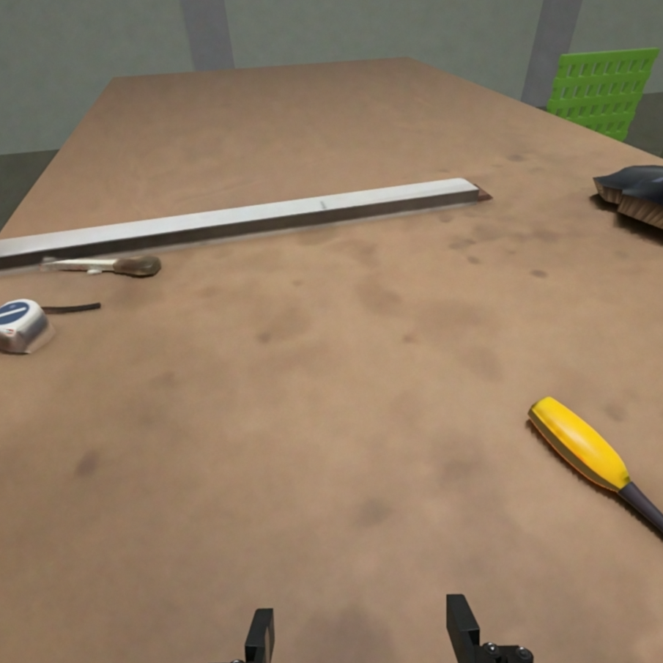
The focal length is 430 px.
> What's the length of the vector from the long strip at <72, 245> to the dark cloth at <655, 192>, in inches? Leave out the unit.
31.7
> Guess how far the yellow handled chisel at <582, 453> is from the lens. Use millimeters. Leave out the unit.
320
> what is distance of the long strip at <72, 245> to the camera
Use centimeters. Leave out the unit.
59.4
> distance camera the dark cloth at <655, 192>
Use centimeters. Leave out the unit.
59.3
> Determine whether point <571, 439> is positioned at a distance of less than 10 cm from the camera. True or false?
False
